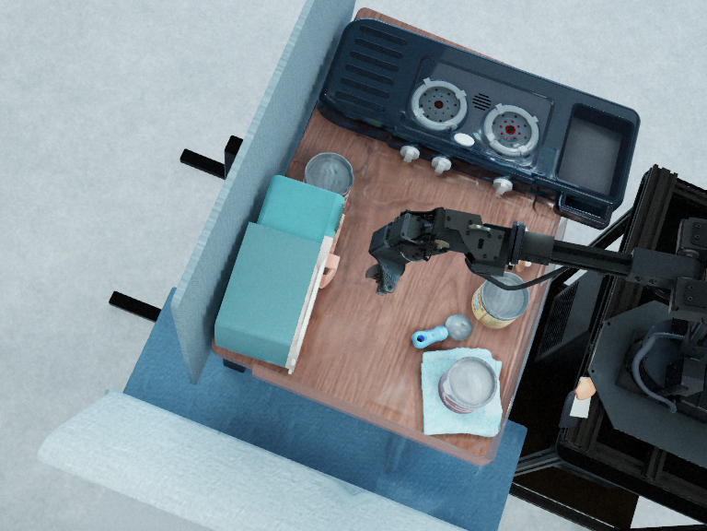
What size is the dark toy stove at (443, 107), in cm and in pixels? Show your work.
Real span ≈ 46.6 cm
Endpoints: (328, 67), (629, 174)
Apparent span = √((629 − 328)² + (174 − 67)²) = 319 px
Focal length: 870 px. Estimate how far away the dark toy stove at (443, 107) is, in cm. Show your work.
Distance = focal length × real span / apparent span = 870 × 46.6 / 319 = 127.1 cm
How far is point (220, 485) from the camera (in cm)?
100.8
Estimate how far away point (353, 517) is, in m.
1.031
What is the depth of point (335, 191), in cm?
117.0
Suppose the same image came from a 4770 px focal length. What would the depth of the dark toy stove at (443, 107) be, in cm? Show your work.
Distance = focal length × real span / apparent span = 4770 × 46.6 / 319 = 696.8 cm
